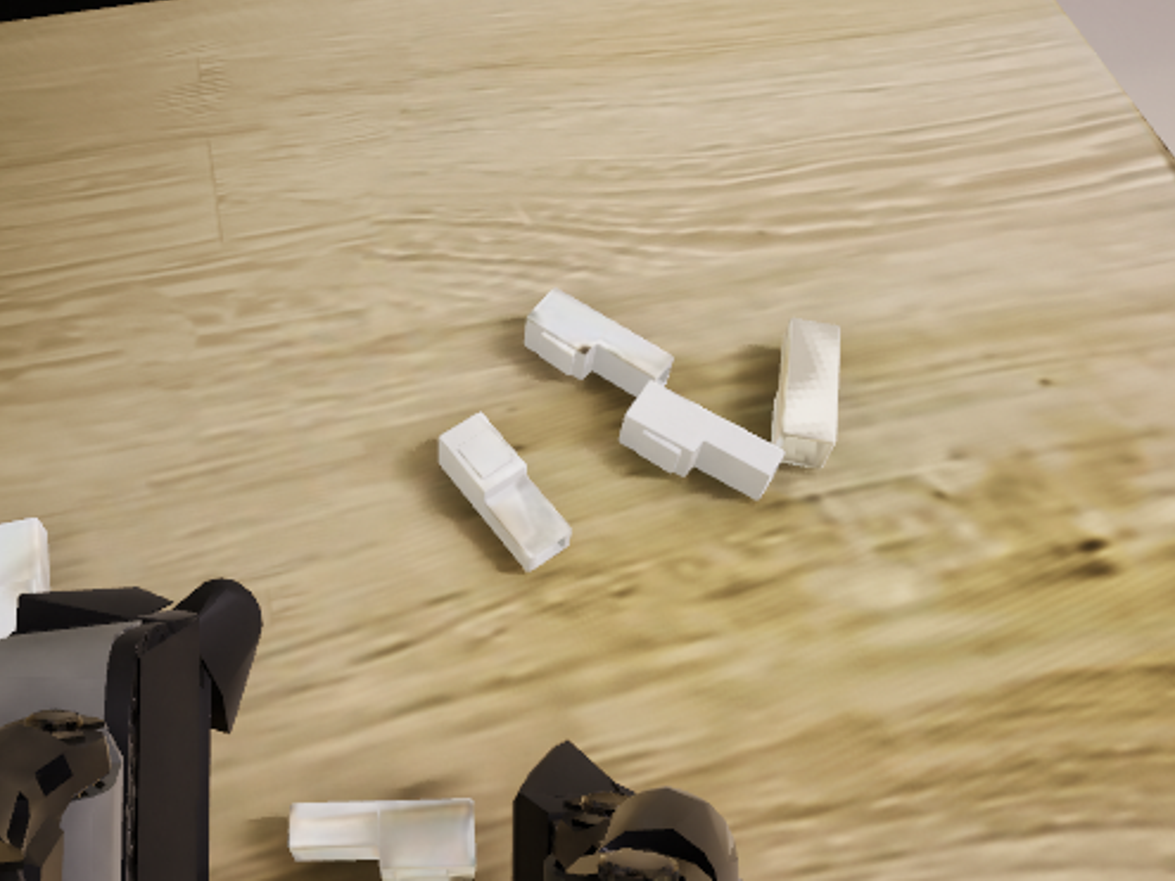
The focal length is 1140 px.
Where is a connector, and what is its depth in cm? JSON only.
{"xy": [808, 383], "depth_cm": 19.7}
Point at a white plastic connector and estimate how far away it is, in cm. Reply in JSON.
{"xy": [331, 834], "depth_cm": 15.8}
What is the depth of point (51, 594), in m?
0.12
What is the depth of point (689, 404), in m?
0.20
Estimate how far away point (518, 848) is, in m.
0.13
